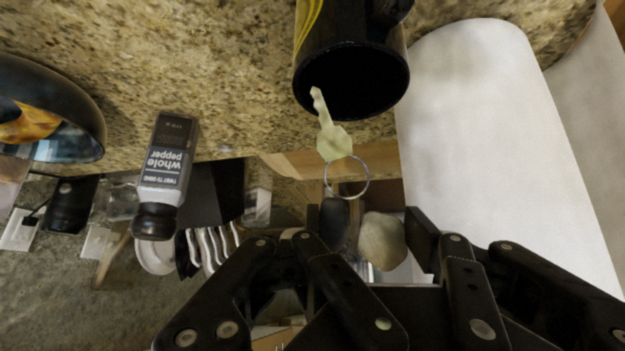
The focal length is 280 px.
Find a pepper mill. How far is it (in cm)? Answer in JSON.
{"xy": [157, 185], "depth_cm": 35.4}
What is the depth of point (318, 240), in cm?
11.6
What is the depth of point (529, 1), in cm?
23.9
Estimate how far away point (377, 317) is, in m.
0.072
